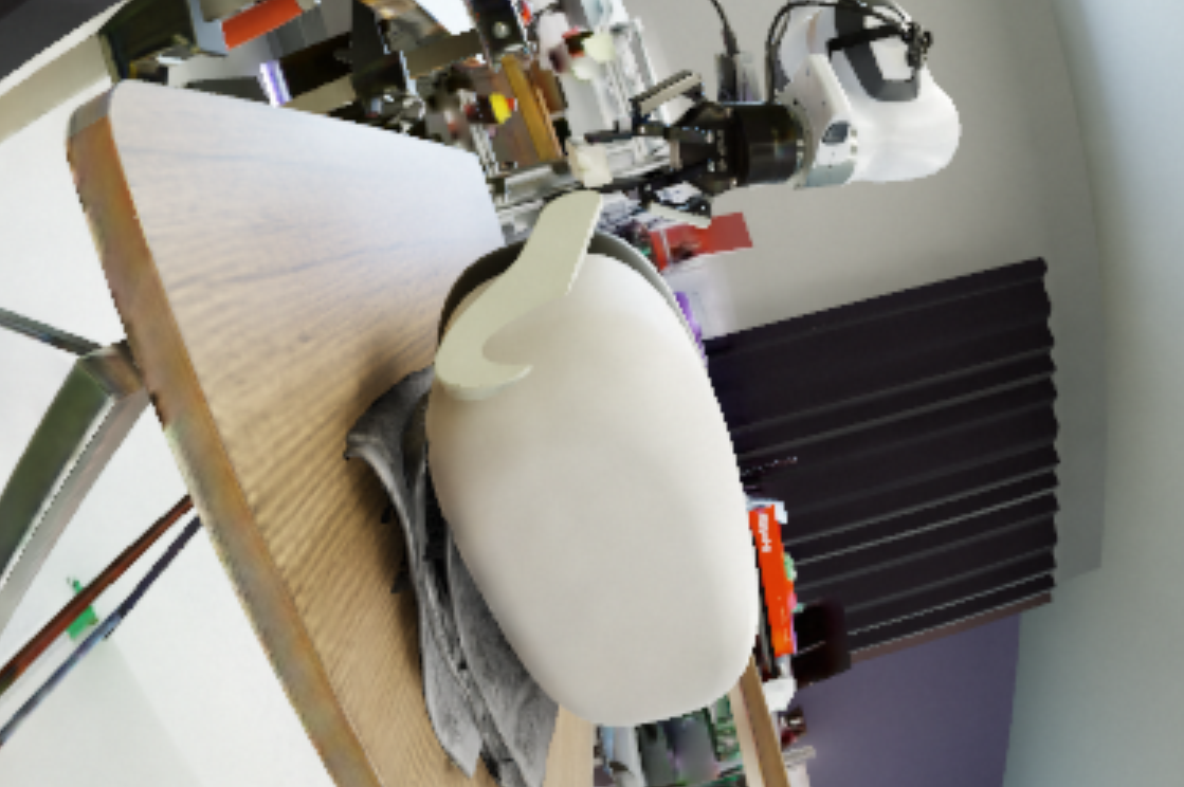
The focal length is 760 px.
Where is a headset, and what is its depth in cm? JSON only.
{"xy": [541, 445], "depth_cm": 21.8}
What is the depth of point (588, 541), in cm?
23.5
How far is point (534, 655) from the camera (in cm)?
27.4
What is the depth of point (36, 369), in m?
0.973
